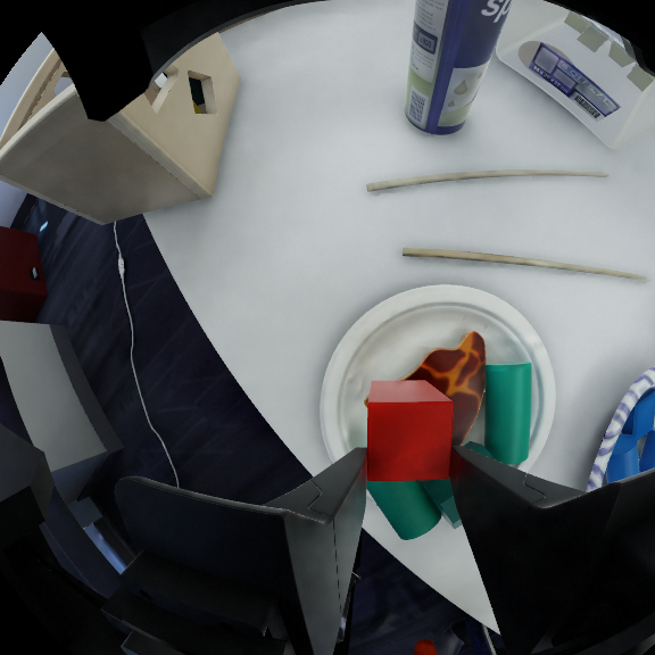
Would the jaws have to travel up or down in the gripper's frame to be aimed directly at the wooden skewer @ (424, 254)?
up
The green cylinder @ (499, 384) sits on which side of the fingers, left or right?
right
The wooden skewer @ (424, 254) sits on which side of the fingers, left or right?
right
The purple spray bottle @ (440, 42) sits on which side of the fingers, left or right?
right
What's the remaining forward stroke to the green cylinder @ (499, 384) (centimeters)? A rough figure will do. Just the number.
6
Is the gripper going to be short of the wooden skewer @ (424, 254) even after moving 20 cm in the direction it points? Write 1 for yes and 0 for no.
0
